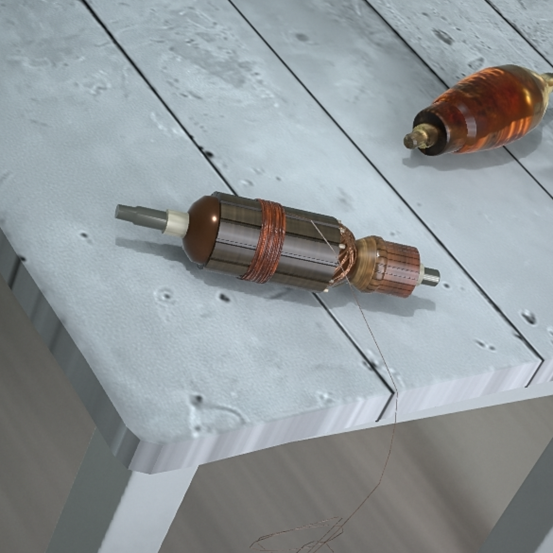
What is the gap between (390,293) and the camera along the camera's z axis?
0.67 m

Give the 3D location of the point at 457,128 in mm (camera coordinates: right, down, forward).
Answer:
(90, -73, 772)

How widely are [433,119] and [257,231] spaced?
169 mm

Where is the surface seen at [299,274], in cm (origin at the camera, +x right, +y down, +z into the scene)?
(0.9, -0.1, 64.8)

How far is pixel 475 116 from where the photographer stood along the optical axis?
30.55 inches

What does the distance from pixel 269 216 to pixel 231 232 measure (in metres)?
0.02

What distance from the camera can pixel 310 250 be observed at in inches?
25.38

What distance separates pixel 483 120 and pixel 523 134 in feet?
0.13

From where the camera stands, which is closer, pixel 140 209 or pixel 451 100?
pixel 140 209

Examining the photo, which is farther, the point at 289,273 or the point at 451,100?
the point at 451,100

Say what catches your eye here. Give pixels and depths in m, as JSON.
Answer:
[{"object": "copper wound motor armature", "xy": [290, 257], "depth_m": 0.643}]

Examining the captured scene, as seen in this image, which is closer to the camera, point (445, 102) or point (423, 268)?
point (423, 268)

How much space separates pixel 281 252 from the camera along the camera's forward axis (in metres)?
0.64

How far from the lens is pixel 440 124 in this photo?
30.28 inches

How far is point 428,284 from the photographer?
67.7 cm

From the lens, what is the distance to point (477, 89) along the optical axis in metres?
0.79

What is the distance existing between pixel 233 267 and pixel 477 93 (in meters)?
0.20

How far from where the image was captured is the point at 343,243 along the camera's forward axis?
0.65 meters
